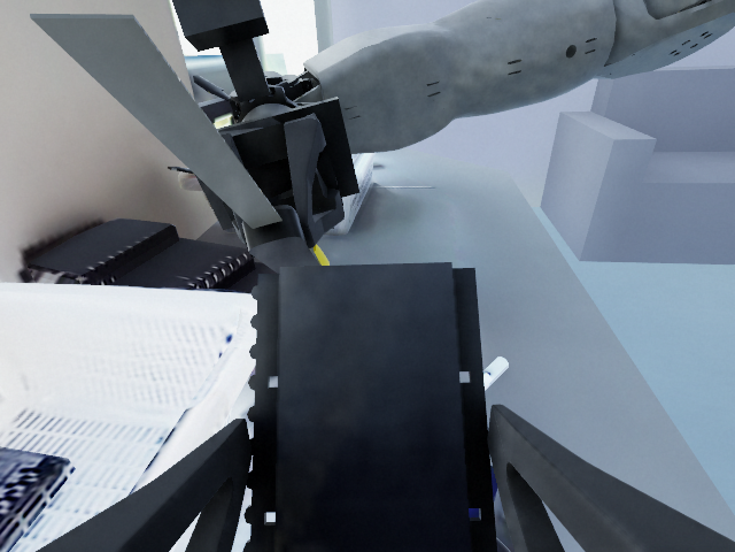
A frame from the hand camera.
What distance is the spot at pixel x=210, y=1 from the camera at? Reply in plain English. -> Along the camera's viewing axis, the spot at pixel x=210, y=1 is 19.6 centimetres out.
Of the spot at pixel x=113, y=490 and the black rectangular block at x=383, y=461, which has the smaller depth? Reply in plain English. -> Between the black rectangular block at x=383, y=461 and the spot at pixel x=113, y=490, the nearer to the camera turns out to be the black rectangular block at x=383, y=461.
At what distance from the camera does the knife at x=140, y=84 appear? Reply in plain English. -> Seen from the camera, the knife at x=140, y=84 lies at a depth of 7.4 centimetres.
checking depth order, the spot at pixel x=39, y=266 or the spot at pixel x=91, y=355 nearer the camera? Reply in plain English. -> Comparing the spot at pixel x=39, y=266 and the spot at pixel x=91, y=355, the smaller distance from the camera belongs to the spot at pixel x=91, y=355.
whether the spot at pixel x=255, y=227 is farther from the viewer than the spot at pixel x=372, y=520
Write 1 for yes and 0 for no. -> 1
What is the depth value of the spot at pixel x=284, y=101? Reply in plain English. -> The camera's distance to the spot at pixel x=284, y=101 comes out to 29.2 centimetres.
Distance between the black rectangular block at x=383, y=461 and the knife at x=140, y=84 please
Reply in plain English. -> Going straight from the black rectangular block at x=383, y=461 to the knife at x=140, y=84 covers 10.2 centimetres.
